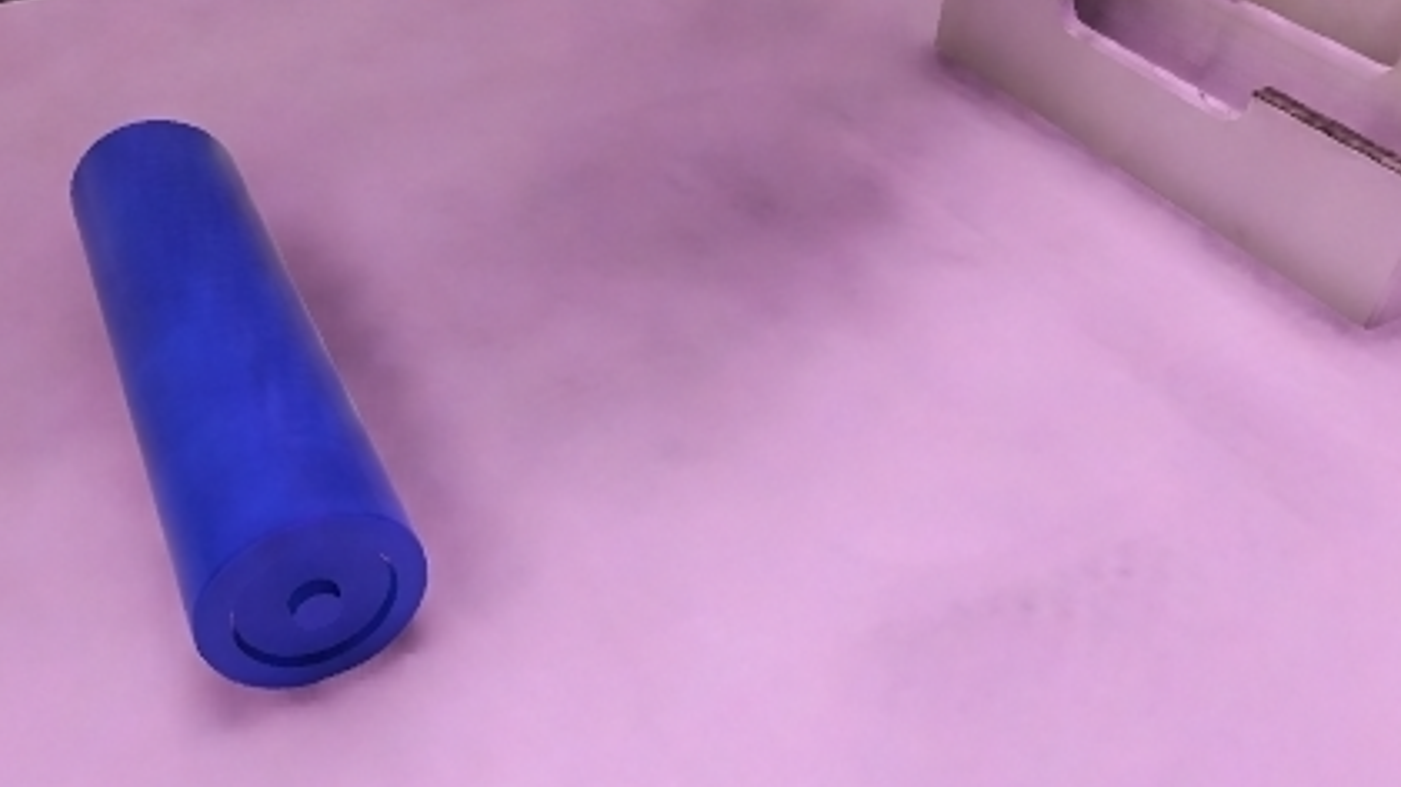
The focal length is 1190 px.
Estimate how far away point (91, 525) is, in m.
0.082
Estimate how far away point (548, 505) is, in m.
0.082
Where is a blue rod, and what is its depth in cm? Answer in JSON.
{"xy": [288, 515], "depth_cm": 6.3}
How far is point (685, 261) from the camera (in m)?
0.102
